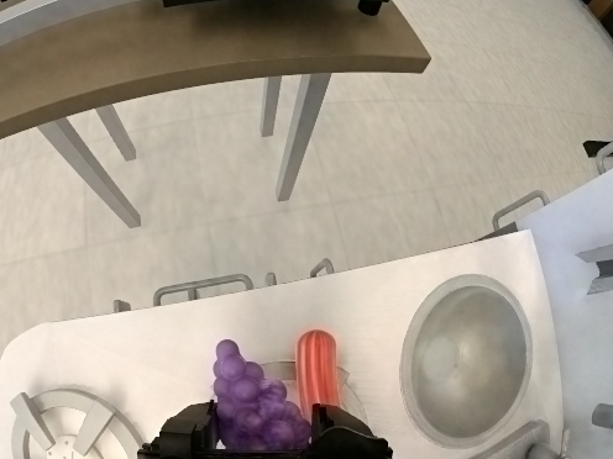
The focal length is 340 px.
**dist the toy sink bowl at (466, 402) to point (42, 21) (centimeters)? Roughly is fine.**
The segment joining the toy sink bowl at (466, 402) and point (42, 21) has a length of 49cm.

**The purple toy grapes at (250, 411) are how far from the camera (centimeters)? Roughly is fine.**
The estimated depth of the purple toy grapes at (250, 411) from the camera is 13cm.

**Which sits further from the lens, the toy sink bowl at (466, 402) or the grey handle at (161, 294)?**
Ranking the grey handle at (161, 294) and the toy sink bowl at (466, 402) by depth, the farther comes out as the grey handle.

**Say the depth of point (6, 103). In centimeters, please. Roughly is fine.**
Seen from the camera, point (6, 103) lies at a depth of 16cm.

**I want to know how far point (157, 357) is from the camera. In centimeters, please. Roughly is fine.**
The distance from the camera to point (157, 357) is 22cm.

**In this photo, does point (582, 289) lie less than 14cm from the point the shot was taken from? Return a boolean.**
False

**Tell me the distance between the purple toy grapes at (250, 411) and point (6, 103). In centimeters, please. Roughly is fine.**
The distance of the purple toy grapes at (250, 411) from point (6, 103) is about 26cm.

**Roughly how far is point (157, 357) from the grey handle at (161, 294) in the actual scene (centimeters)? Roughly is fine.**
The segment joining point (157, 357) and the grey handle at (161, 294) has a length of 15cm.

